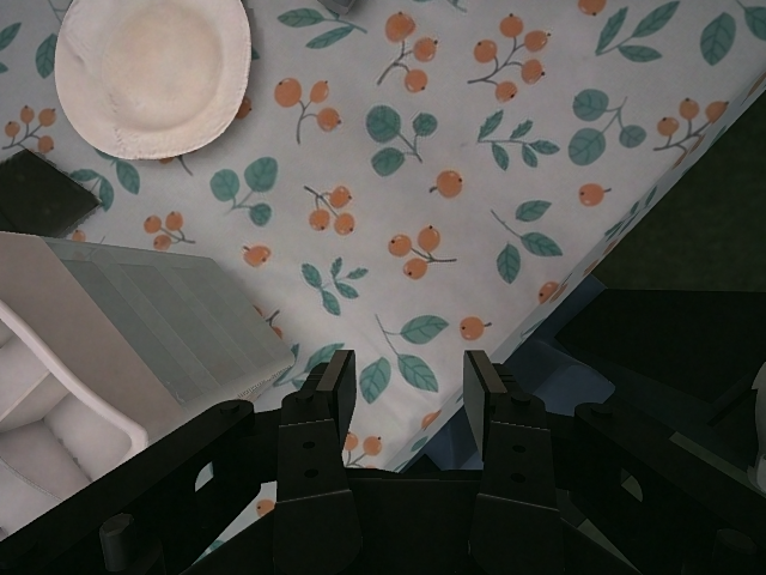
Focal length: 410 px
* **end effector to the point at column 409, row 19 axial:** 0.295 m
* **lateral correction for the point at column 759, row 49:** Right by 0.300 m
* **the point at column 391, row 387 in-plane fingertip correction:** Left by 0.013 m, down by 0.111 m
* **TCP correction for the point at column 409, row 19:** Right by 0.000 m, up by 0.231 m
